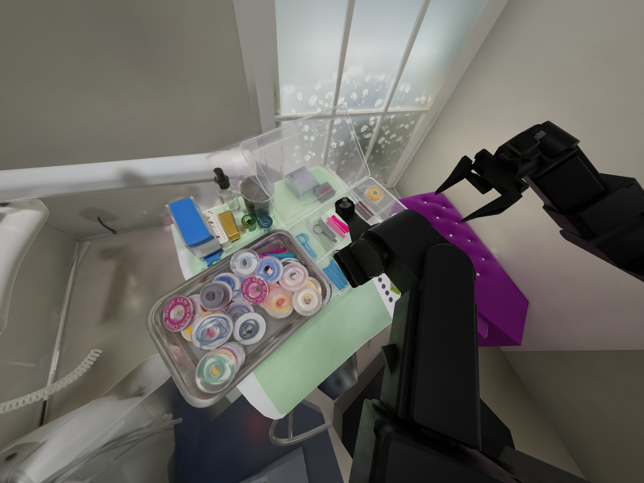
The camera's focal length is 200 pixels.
### distance camera the clear plastic storage box at x=319, y=165
(a) 32.6 cm
(b) 67.2 cm
(c) 96.6 cm
(d) 46.8 cm
d

### distance camera the blue topped box at x=192, y=215
(a) 72.9 cm
(b) 16.1 cm
(c) 155.2 cm
(d) 34.3 cm
d

### distance camera the elastic spool at x=281, y=303
(a) 64.3 cm
(b) 108.7 cm
(c) 183.7 cm
(d) 38.1 cm
d

### distance camera pixel x=424, y=443
(a) 18.4 cm
(b) 11.9 cm
b

